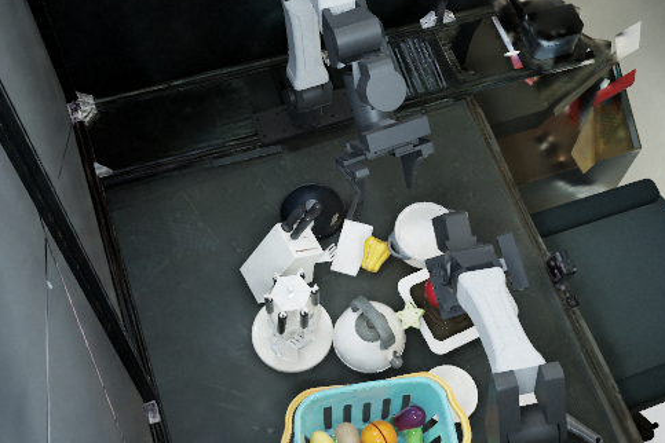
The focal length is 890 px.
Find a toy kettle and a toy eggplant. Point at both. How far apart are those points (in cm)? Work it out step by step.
Toy kettle: at (384, 352), depth ≈ 148.7 cm
Toy eggplant: at (408, 420), depth ≈ 142.6 cm
Difference across the image ≈ 10.5 cm
Depth difference = 148.7 − 142.6 = 6.1 cm
Total distance = √(difference across the image² + depth difference²) = √(10.5² + 6.1²) = 12.1 cm
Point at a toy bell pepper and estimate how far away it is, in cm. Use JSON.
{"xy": [377, 248], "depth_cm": 158.5}
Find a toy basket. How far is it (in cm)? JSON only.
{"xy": [424, 394], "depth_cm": 141.9}
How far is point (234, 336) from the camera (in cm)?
153.2
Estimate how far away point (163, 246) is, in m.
1.599
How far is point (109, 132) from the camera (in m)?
1.701
